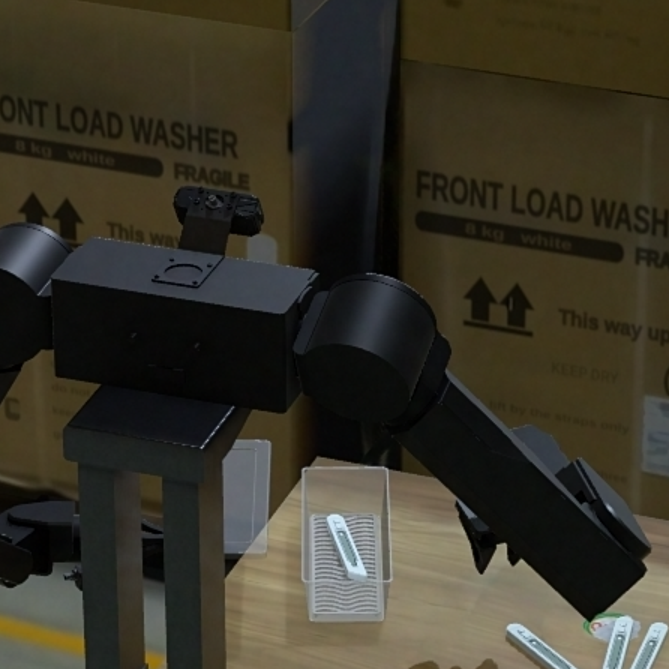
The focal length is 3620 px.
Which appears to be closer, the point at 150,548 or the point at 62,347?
the point at 62,347

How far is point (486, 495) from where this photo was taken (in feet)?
12.449

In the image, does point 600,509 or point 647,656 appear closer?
point 600,509

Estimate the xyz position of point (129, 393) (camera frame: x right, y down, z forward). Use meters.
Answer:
(-0.214, 0.062, 3.787)

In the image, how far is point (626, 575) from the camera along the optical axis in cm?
386.8

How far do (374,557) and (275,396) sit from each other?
0.803m

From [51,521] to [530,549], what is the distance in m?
0.724

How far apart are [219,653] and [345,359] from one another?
14.98 inches

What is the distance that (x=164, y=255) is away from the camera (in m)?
3.816

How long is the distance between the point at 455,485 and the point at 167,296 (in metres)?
0.364

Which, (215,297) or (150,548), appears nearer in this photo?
(215,297)

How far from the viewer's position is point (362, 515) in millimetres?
4600

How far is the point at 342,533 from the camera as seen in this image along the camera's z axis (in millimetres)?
4538

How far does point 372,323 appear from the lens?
3.698 m

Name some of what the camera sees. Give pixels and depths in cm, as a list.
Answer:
- clear plastic case (365, 597): 436.1 cm

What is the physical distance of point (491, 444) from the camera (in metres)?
3.777

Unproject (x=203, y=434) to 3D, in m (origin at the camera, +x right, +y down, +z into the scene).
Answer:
(-0.135, 0.102, 3.708)

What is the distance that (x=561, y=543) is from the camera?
3.836 m
